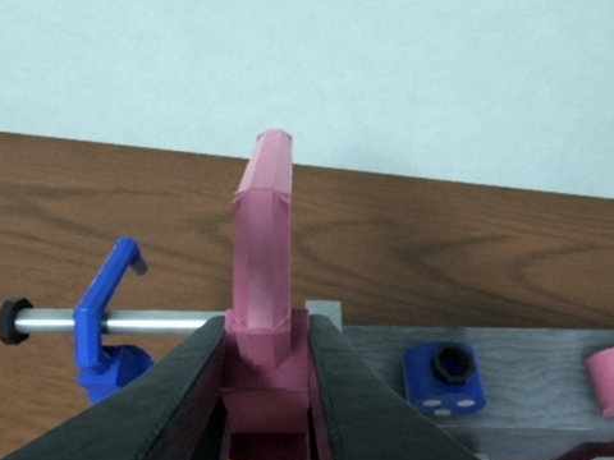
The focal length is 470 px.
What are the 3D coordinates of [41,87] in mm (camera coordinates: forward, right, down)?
(482, -275, -148)

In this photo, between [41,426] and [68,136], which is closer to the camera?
[41,426]

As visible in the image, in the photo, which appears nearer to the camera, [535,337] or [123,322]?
[123,322]

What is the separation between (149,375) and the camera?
6.7 cm

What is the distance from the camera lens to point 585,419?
0.865ft

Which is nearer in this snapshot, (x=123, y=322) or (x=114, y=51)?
(x=123, y=322)

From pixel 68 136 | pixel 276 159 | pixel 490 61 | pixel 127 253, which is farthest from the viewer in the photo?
pixel 68 136

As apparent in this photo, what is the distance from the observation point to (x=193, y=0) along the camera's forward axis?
38.5cm

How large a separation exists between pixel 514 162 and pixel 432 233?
110 mm

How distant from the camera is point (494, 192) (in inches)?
19.25

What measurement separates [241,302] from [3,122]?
0.583 meters

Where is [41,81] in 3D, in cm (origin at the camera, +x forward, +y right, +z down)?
(47.5, -27.1, -15.2)

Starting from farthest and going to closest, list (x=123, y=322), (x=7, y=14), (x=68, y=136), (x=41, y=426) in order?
(x=68, y=136), (x=7, y=14), (x=41, y=426), (x=123, y=322)

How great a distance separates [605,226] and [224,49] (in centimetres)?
39.6

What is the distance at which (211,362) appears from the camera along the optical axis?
0.075m

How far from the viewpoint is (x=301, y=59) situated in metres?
0.414

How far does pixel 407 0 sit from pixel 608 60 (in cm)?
16.7

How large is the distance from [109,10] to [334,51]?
198mm

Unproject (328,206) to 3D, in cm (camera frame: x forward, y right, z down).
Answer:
(47.5, 2.1, -2.4)

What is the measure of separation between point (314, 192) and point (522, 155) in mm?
205

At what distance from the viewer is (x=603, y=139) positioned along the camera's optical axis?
435 millimetres

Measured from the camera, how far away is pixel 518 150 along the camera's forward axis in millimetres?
458

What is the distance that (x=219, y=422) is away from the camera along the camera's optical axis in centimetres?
8.7
